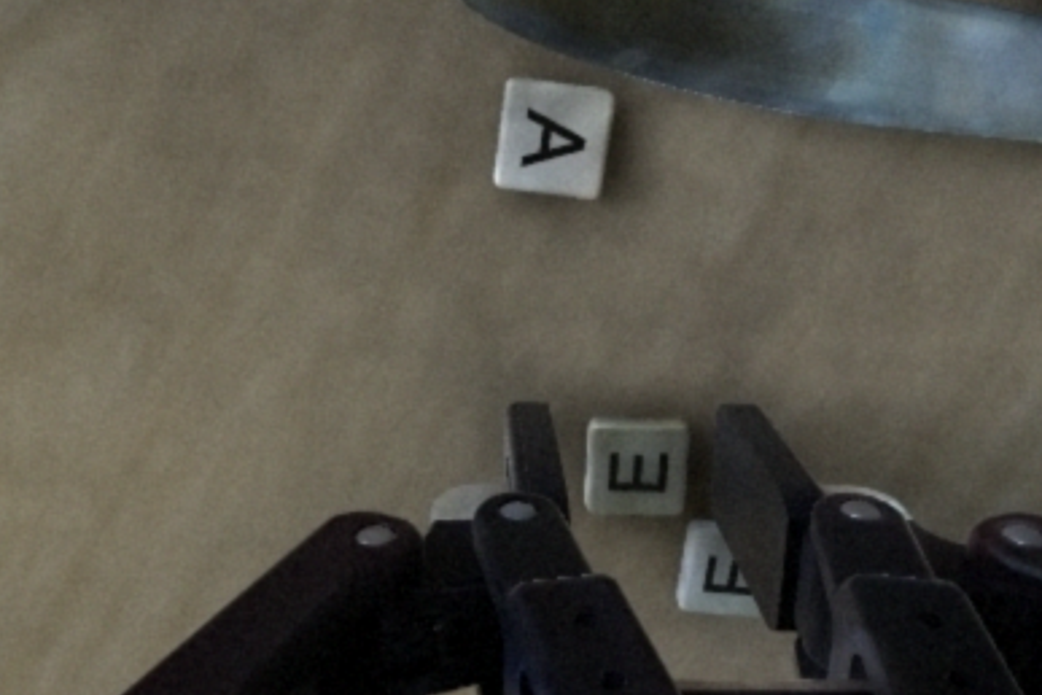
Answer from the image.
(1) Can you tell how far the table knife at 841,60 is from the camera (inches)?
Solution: 6.3 in from the camera.
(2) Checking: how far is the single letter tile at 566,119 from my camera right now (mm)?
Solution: 161 mm, roughly.
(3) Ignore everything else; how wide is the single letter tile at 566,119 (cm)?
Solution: I'd estimate 1.9 cm.
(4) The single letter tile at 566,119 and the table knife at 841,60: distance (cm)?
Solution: Roughly 4.7 cm in a straight line.
